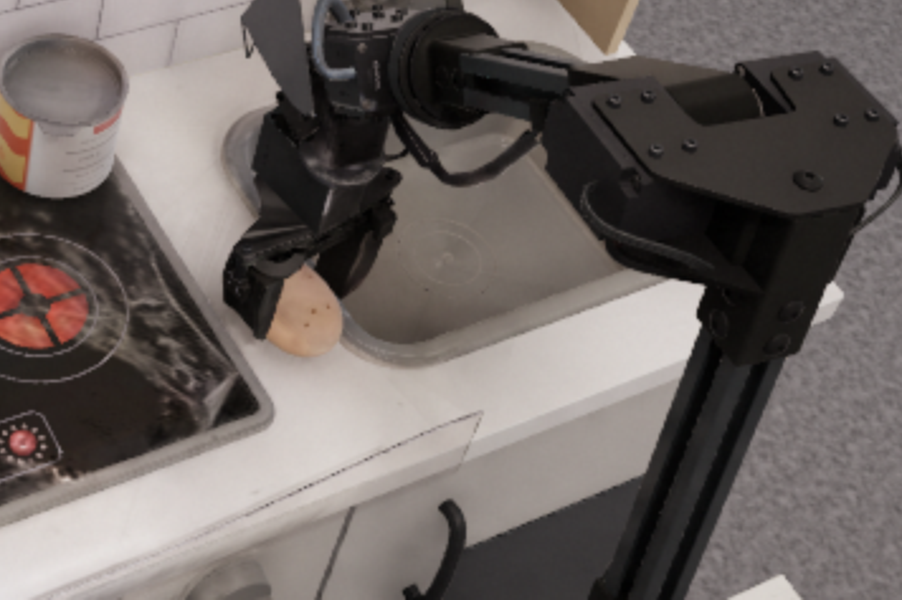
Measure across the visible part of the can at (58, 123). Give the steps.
Real size ≈ 8.4 cm
Edge pixels: (53, 197), (65, 33)
Size in the image = √((65 − 53)² + (197 − 33)²) = 164 px
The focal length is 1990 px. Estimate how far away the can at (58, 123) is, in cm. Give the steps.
Depth = focal length × real size / size in the image = 1990 × 8.4 / 164 = 101.9 cm
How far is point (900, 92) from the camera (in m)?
2.207
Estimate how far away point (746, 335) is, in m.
0.596
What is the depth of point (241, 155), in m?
1.054
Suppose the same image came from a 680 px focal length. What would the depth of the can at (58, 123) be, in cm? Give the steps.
Depth = focal length × real size / size in the image = 680 × 8.4 / 164 = 34.8 cm
